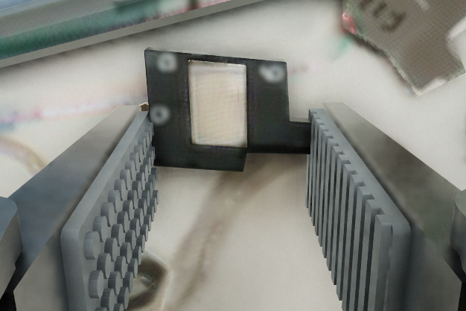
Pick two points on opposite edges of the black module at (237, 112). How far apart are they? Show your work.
Real span ≈ 2.9 cm
Opposite edges: (148, 106), (289, 116)
Span in pixels = √((289 - 148)² + (116 - 106)²) = 141 px
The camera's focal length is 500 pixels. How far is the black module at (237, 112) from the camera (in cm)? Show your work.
Distance = focal length · real span / span in pixels = 500 · 2.9 / 141 = 10.3 cm
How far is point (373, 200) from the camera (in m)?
0.06
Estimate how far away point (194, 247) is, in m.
0.13
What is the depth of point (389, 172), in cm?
6.7
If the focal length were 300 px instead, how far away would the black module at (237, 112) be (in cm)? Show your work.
Distance = focal length · real span / span in pixels = 300 · 2.9 / 141 = 6.2 cm
